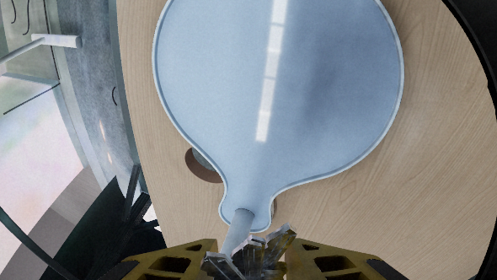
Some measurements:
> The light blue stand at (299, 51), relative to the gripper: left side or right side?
Right.
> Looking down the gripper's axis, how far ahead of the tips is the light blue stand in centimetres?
Approx. 6.6 centimetres.
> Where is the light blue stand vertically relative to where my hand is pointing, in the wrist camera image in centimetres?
7.9 centimetres up.
